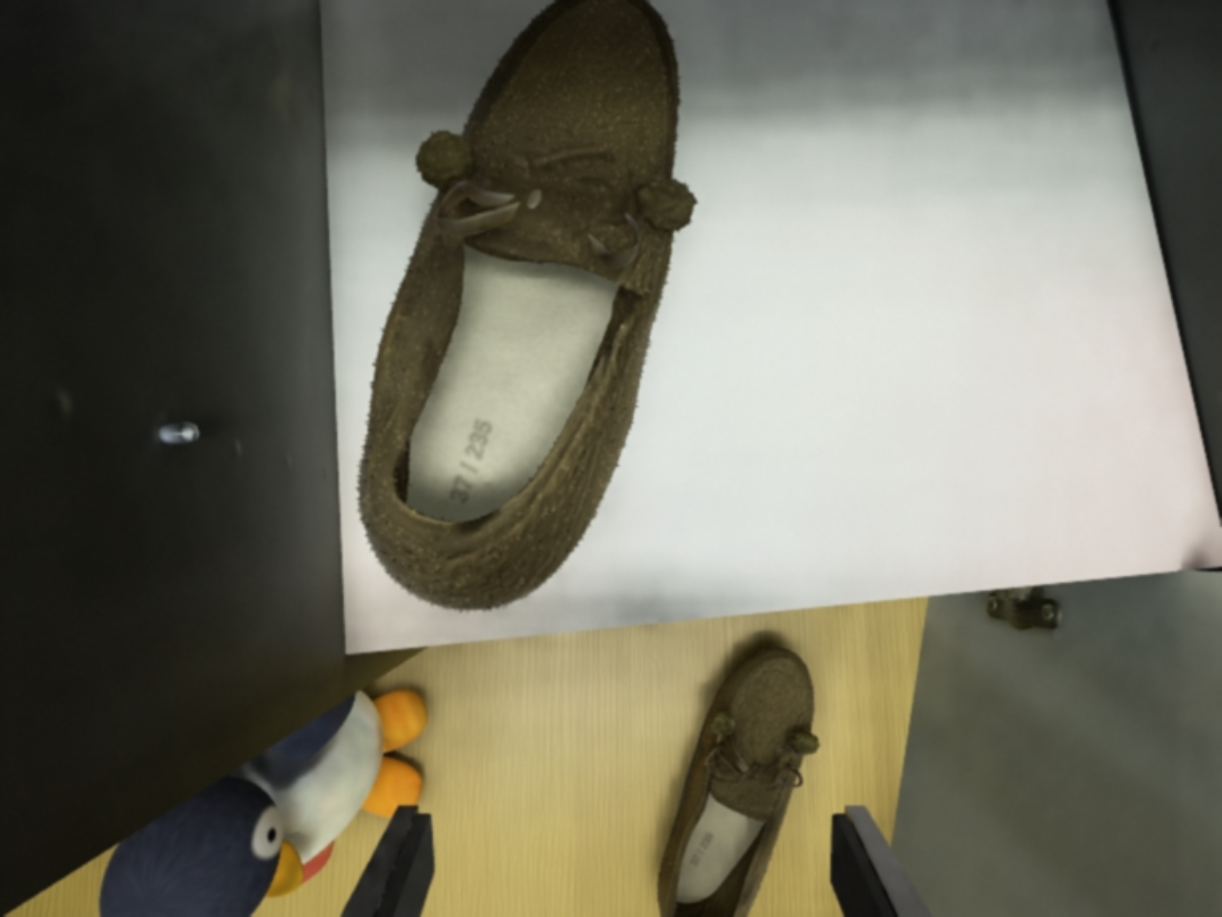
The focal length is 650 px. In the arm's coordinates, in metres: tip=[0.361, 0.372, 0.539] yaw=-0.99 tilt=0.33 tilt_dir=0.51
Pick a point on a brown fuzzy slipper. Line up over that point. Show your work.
Brown fuzzy slipper: at (500, 438)
Where the gripper would land: (604, 607)
Gap right in the picture: about -0.043 m
Gap up in the picture: about 0.099 m
Picture right, in the arm's axes = (cos(yaw), sin(yaw)) = (cos(-0.99), sin(-0.99)) = (0.549, -0.836)
Picture up, in the arm's axes = (-sin(yaw), cos(yaw)) = (0.836, 0.549)
Move = gap right * picture right + gap up * picture up = -0.043 * (0.549, -0.836) + 0.099 * (0.836, 0.549) = (0.059, 0.090) m
Target = tip + move = (0.361, 0.372) + (0.059, 0.090) = (0.420, 0.462) m
Length of the move = sqrt(0.059^2 + 0.090^2) = 0.108 m
Lined up before the move (within 0.02 m)? 0.108 >= 0.02, so no
